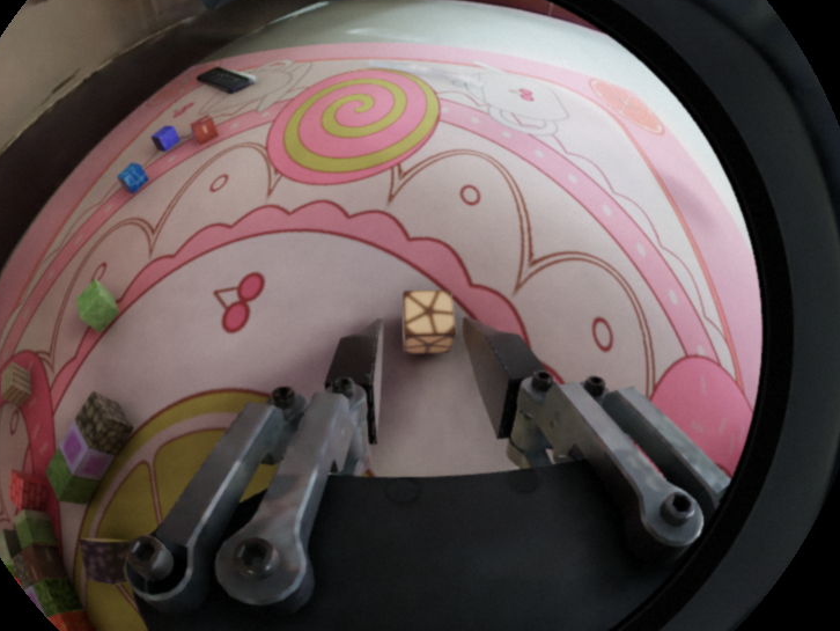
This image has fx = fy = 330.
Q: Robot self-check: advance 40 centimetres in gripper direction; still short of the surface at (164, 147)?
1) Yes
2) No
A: 2
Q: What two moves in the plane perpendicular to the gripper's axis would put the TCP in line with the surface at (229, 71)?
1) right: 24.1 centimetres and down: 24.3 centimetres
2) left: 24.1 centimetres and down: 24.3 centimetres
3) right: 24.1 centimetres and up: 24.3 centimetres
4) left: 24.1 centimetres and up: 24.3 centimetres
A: 4
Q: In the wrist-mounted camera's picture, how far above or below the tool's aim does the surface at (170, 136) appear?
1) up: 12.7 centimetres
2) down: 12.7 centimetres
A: 1
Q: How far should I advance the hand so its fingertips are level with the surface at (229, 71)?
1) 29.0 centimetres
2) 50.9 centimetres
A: 1
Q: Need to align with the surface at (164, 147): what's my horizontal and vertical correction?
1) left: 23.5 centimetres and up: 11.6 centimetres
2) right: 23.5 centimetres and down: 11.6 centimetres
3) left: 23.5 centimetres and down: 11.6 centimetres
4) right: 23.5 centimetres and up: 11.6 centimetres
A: 1
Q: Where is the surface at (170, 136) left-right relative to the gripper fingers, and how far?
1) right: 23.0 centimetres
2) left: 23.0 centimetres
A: 2
